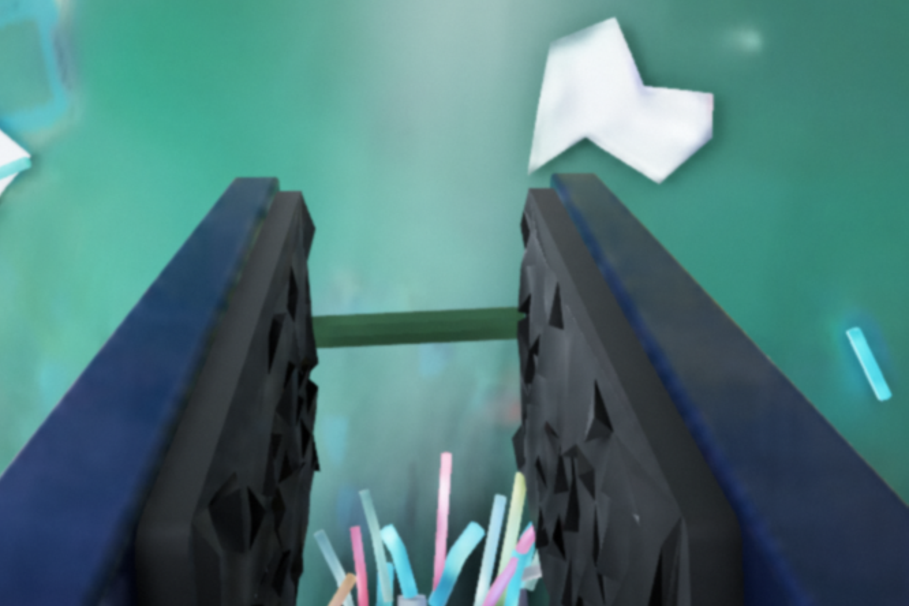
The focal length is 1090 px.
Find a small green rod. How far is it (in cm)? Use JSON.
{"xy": [328, 326], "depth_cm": 8.9}
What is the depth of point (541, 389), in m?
0.078
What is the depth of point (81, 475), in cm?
4.2
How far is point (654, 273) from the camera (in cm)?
6.4
